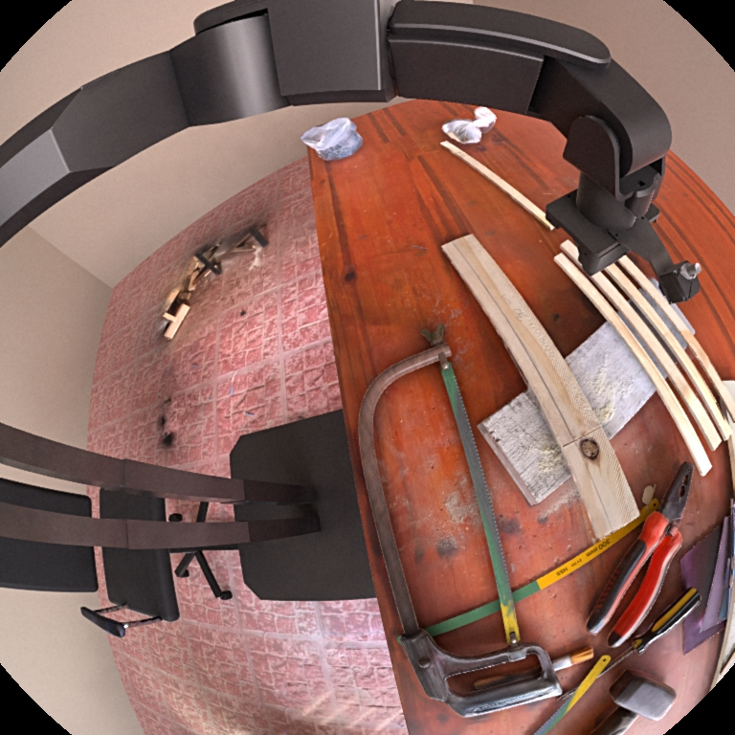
camera distance: the grey weathered plank at (516, 438) less than the black office chair at (136, 576)?
Yes.

How far off is the spot at pixel (330, 555) from the plastic bag at (483, 119)? Use inches. A rough figure will do. Don't use digits.
Forty-six inches.

The wooden board at (547, 377) — depth? Use inches. A rough figure will do. Don't use digits.
Eleven inches.

The dark purple sheet at (681, 559) and the black office chair at (136, 576): distance? Use inches. A rough figure will do. Don't use digits.
Fifty-four inches.

how far away is the dark purple sheet at (681, 559) from the camera in this shot
Use inches. A rough figure will do. Don't use digits.
Seven inches.

What's the front-to-back distance from the red black pliers at (656, 522) to the plastic bag at (483, 119), relative to the camera? Use inches. A rough figure will do. Don't use digits.
Eleven inches.

What depth does the camera see the spot at pixel (160, 505) at? Use inches. A rough figure will do. Don't use digits.
Thirty-four inches.

How far off is the spot at pixel (543, 246) from whoever took this picture? Use inches. A rough figure will do. Don't use digits.
Fifteen inches.

